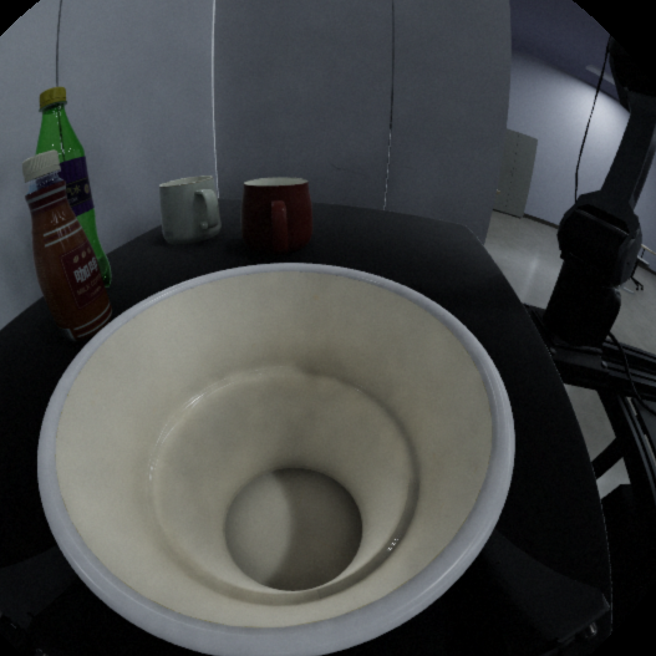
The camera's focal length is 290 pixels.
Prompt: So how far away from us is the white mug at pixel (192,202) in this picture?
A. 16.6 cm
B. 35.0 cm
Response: B.

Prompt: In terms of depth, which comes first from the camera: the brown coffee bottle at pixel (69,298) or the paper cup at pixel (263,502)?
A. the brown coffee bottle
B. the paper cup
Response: B.

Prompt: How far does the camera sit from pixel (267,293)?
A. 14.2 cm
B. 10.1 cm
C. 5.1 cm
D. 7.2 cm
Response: D.

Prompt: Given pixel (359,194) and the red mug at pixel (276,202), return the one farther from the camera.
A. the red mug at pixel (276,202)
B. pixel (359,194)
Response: B.

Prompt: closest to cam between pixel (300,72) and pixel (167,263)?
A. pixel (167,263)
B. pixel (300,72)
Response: A.

